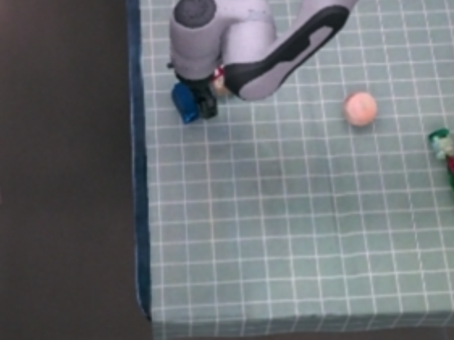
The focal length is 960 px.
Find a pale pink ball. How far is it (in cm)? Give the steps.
Position in the image: (357, 107)
Edges: (342, 108), (376, 108)
Size in the image = 376 - 342 = 34 px
Real size ≈ 6.2 cm
Distance = focal length · real size / size in the image = 960 · 6.2 / 34 = 175.1 cm
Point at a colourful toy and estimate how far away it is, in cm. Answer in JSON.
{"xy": [438, 138], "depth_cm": 184.2}
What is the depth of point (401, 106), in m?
1.906
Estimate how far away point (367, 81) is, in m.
1.929
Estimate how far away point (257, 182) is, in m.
1.836
